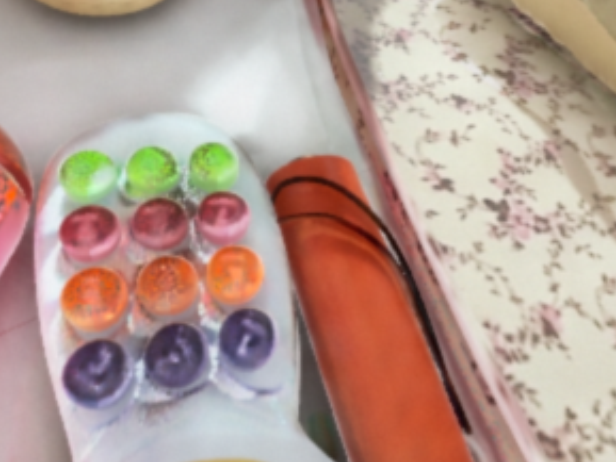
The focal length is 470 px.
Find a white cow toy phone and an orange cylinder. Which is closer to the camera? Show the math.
White cow toy phone: at (186, 299), depth: about 10.9 cm
Orange cylinder: at (322, 243), depth: about 13.3 cm
Depths: 10.9 < 13.3
Answer: white cow toy phone
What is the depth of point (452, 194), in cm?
16.4
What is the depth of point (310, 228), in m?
0.136
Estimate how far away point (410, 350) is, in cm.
12.2
